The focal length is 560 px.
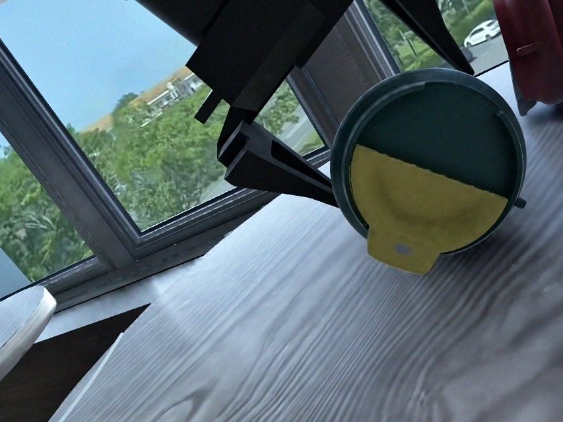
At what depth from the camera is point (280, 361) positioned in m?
0.27

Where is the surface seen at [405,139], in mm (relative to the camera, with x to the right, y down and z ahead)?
(53, -31, 240)

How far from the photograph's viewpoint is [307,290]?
1.055 ft

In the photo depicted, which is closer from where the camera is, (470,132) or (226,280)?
(470,132)

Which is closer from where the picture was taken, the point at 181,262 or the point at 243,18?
the point at 243,18

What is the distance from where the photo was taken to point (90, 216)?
1004 mm

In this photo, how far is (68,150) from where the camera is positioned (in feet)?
3.10

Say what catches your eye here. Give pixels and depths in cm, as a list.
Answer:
- cup (439, 180): 23.8 cm

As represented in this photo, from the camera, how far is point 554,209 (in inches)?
9.79

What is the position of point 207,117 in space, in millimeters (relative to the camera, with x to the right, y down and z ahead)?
(-34, -44, 262)

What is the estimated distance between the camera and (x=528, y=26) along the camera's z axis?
0.987 feet

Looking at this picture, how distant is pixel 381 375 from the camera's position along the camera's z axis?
8.57 inches

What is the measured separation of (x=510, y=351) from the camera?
189mm

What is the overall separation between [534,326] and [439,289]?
0.06m

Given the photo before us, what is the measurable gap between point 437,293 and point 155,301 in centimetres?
28.7

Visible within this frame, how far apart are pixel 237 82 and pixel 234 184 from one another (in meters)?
0.09

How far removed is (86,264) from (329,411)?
95.4cm

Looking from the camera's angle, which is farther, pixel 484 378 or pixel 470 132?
pixel 470 132
